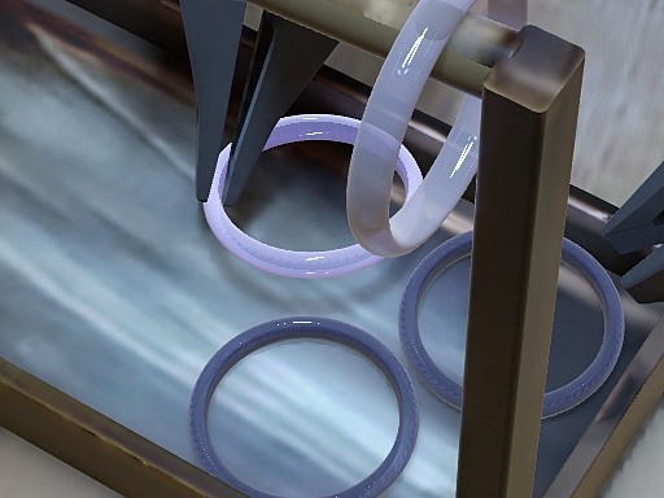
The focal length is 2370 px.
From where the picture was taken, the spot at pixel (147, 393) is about 72.3 cm away.
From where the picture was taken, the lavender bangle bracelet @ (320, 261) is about 71.7 cm away.
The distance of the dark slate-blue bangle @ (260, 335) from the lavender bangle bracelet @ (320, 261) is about 3.0 cm.
